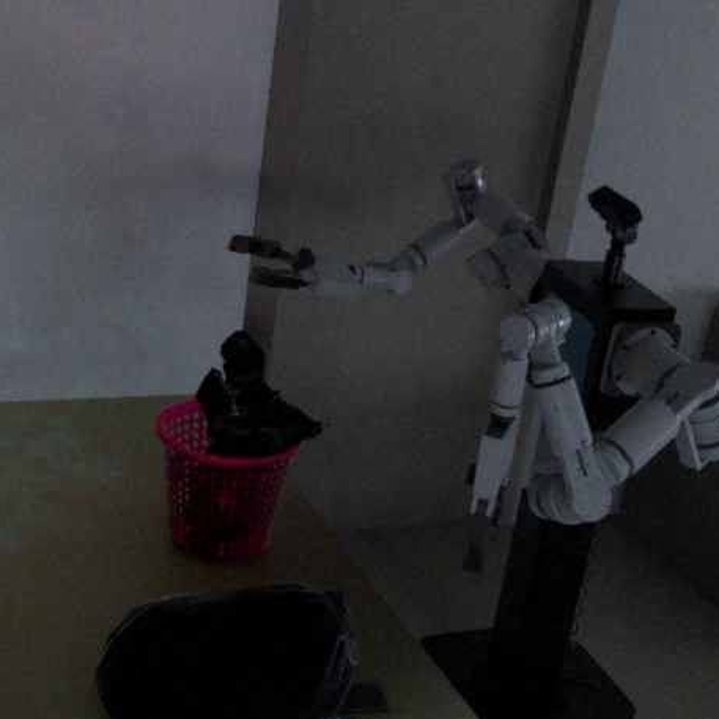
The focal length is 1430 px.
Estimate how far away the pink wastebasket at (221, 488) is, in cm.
272.7
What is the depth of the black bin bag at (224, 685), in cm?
225.4
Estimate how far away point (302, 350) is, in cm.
414.8
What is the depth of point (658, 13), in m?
4.158
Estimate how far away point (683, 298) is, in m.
4.712
